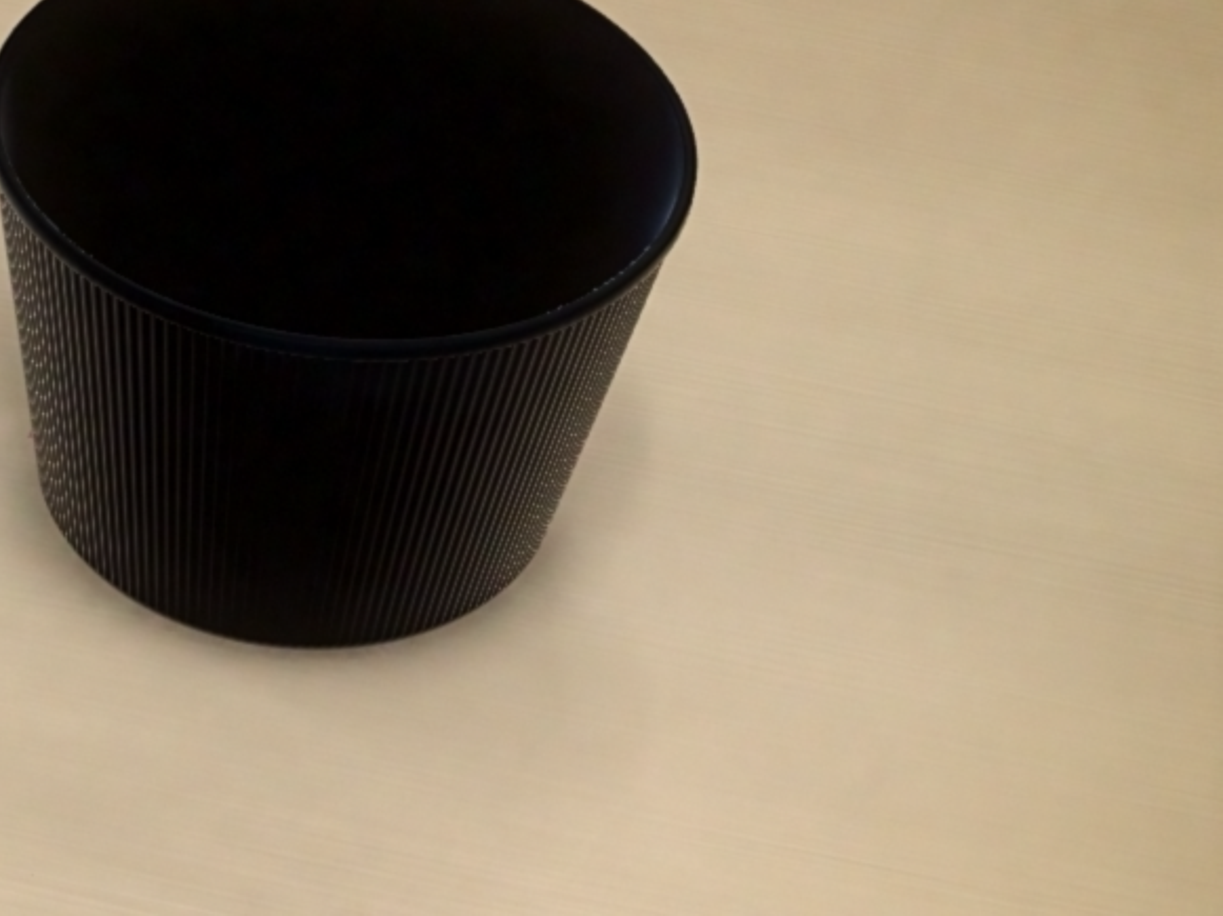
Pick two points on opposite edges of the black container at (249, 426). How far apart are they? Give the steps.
Actual size ≈ 11.8 cm
Opposite edges: (16, 332), (686, 224)
Size in pixels = √((686 - 16)² + (332 - 224)²) = 679 px
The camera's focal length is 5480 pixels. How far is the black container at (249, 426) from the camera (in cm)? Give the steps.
Depth = focal length · actual size / size in pixels = 5480 · 11.8 / 679 = 95.2 cm
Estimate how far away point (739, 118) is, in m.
1.125
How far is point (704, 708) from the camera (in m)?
0.977
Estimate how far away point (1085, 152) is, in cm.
112.8
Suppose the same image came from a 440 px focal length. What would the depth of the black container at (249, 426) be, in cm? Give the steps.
Depth = focal length · actual size / size in pixels = 440 · 11.8 / 679 = 7.6 cm
